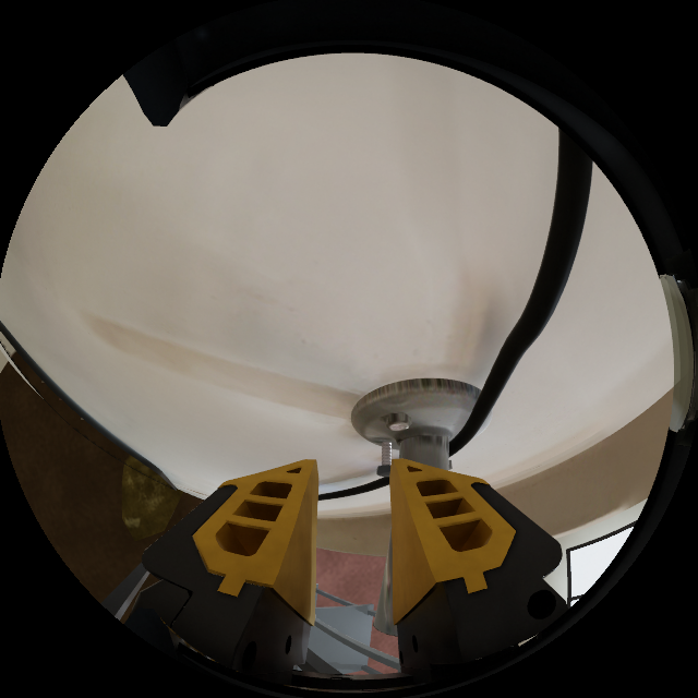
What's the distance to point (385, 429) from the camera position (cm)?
About 11.7cm.

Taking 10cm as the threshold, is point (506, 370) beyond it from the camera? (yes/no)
No.

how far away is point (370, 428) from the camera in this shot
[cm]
About 11.9cm.

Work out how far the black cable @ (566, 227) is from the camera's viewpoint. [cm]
Looks like 3.1cm.

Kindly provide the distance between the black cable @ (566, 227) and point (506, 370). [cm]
5.0cm

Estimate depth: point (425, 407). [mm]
It's about 96mm away.

